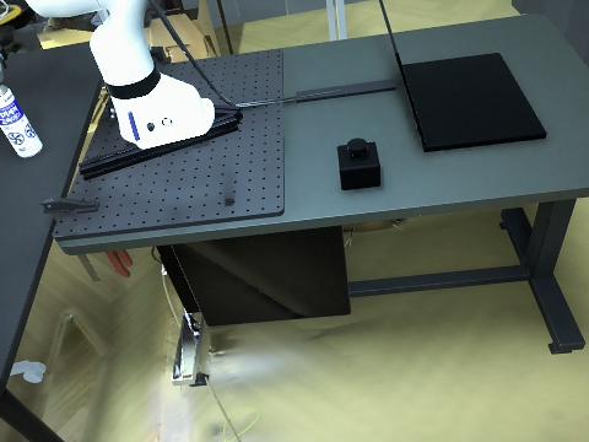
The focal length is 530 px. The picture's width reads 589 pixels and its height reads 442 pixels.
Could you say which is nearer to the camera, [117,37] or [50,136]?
[117,37]

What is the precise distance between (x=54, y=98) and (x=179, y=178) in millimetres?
622

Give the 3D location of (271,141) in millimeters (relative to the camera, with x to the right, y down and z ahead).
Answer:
(-51, -177, 1183)

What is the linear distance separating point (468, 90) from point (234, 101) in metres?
0.56

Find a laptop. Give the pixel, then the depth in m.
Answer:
[501,108], 1.142 m

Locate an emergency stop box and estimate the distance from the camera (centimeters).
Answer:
(356, 172), 101.7 centimeters

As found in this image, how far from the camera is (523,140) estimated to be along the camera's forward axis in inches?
42.48

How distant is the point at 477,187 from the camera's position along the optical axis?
3.314ft

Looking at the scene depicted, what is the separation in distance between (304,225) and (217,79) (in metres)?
0.59

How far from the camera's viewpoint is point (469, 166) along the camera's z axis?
1055 millimetres

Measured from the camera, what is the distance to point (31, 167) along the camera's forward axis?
4.194 feet

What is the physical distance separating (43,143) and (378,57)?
89.2 centimetres

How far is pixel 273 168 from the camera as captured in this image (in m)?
1.12

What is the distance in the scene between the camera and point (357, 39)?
148.1cm

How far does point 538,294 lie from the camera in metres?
1.60

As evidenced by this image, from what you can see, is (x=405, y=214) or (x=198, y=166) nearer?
(x=405, y=214)

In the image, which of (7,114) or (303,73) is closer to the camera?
(7,114)

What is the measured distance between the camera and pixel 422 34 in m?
1.45

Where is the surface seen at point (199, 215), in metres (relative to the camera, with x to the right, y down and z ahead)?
(-0.188, -0.011, 1.047)
